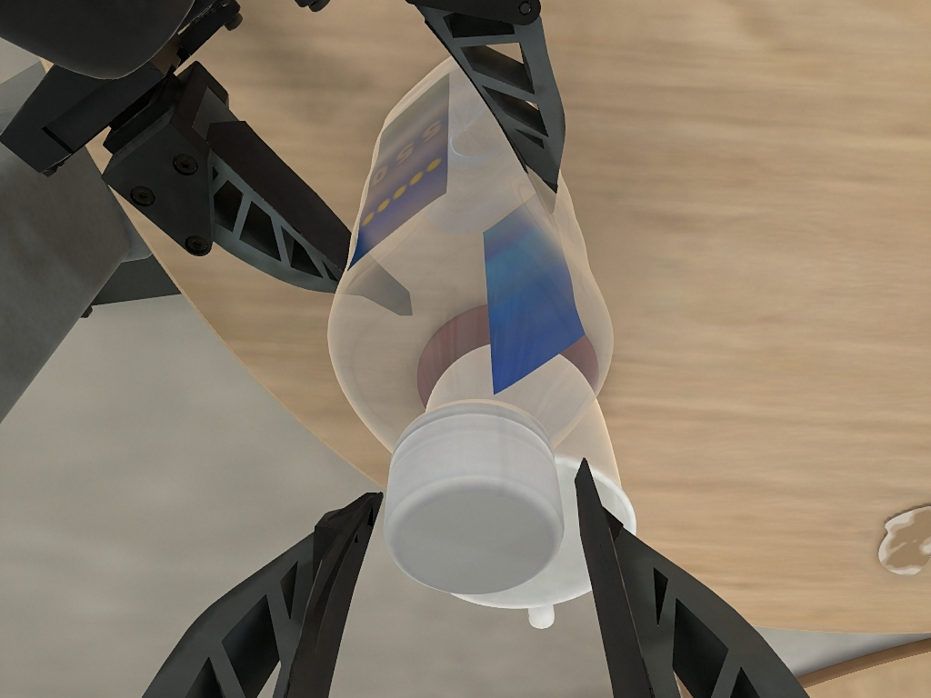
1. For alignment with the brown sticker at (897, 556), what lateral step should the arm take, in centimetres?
right by 27 centimetres
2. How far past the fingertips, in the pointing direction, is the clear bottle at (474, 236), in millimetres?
41 millimetres
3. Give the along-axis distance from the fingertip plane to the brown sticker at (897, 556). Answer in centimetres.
21 centimetres
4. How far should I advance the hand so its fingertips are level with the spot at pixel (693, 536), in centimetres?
21 centimetres
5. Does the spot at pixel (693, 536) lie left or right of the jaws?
right
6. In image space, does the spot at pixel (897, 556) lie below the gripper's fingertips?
yes
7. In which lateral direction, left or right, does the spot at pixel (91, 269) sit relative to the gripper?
left
